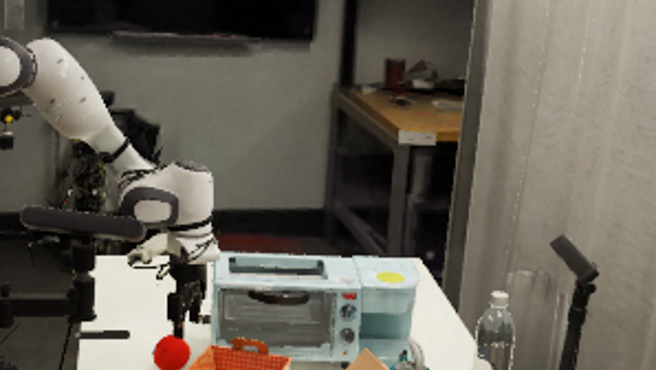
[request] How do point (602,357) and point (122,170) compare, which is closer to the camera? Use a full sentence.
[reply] Weighing point (602,357) against point (122,170) for camera distance, the nearer is point (122,170).
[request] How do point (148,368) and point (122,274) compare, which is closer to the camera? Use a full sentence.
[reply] Weighing point (148,368) against point (122,274) for camera distance, the nearer is point (148,368).
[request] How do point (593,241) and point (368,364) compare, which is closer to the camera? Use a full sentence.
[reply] Weighing point (593,241) against point (368,364) for camera distance, the nearer is point (368,364).
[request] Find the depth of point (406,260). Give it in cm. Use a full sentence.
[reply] The range from the camera to point (406,260) is 272 cm.
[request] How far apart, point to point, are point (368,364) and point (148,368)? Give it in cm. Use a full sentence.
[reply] The estimated distance from point (148,368) to point (368,364) is 51 cm.
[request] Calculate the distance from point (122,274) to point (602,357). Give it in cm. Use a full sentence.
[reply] In the real scene, point (122,274) and point (602,357) are separated by 123 cm, point to point.
